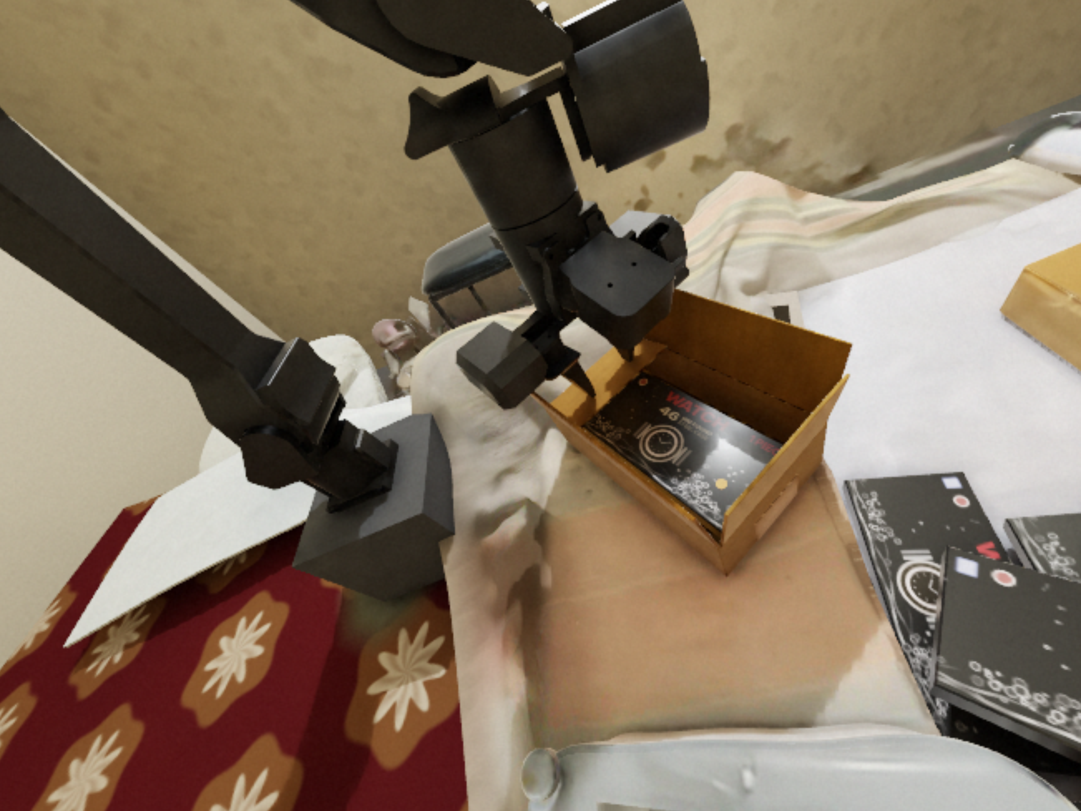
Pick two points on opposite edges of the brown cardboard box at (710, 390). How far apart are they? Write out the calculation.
Actual size ≈ 15.9 cm
Opposite edges: (625, 490), (772, 318)
Size in pixels = √((772 - 625)² + (490 - 318)²) = 226 px
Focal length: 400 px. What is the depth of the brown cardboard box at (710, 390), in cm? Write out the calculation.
Depth = focal length × actual size / size in pixels = 400 × 15.9 / 226 = 28.1 cm
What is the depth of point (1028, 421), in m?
0.336
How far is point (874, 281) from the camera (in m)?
0.470
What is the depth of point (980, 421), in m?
0.349
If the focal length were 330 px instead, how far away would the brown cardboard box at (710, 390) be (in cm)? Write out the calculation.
Depth = focal length × actual size / size in pixels = 330 × 15.9 / 226 = 23.2 cm
